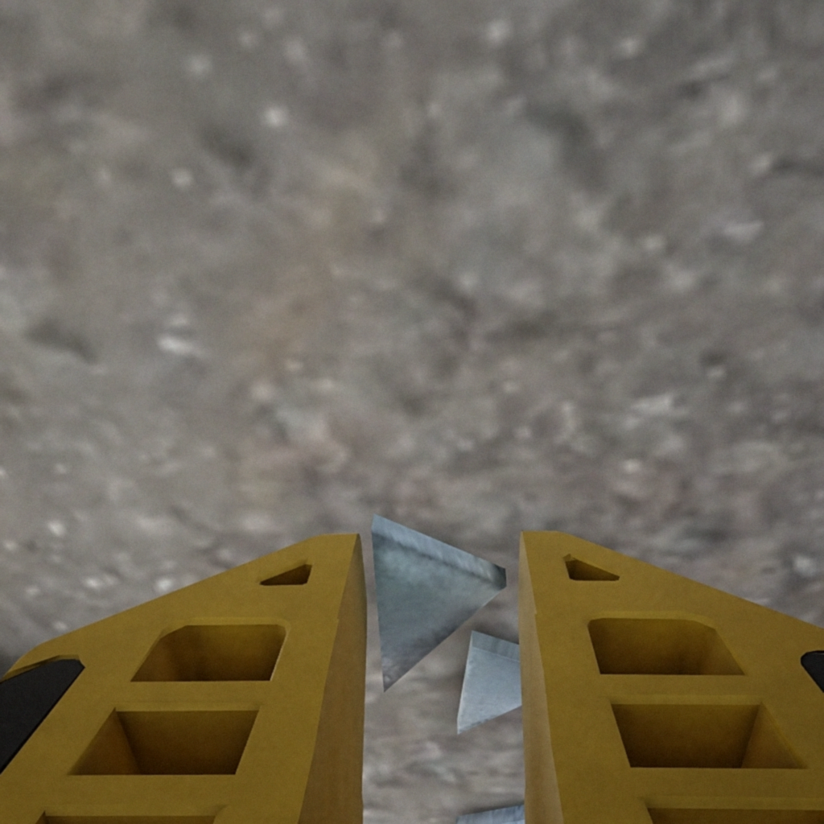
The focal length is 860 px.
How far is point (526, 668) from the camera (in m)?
0.088
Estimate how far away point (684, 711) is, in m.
0.061
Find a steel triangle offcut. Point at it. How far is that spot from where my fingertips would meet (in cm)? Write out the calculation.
Where the fingertips would meet: at (441, 558), depth ≈ 9.8 cm
Steel triangle offcut: at (426, 574), depth ≈ 9.4 cm
Ahead = object depth − fingertip depth = 9.4 − 9.8 = -0.4 cm
Right of the fingertips ≈ -0.2 cm
Down from the fingertips ≈ 0.1 cm
Distance = √(ahead² + right² + down²) = √((-0.4)² + (-0.2)² + 0.1²) = 0.5 cm
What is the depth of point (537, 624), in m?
0.072
